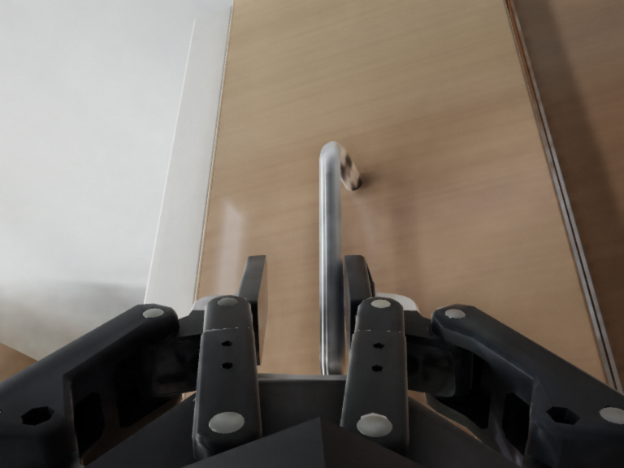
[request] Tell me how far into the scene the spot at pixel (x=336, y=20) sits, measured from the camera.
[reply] Approximately 32.1 cm.
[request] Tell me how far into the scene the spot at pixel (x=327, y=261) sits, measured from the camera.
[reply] Approximately 20.1 cm.
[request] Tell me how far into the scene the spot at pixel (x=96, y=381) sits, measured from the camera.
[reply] Approximately 13.4 cm.
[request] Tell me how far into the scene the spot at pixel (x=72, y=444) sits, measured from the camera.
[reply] Approximately 11.5 cm.
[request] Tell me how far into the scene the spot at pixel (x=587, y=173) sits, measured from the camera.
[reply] Approximately 25.6 cm.
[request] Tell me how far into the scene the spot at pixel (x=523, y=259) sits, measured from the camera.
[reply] Approximately 21.0 cm.
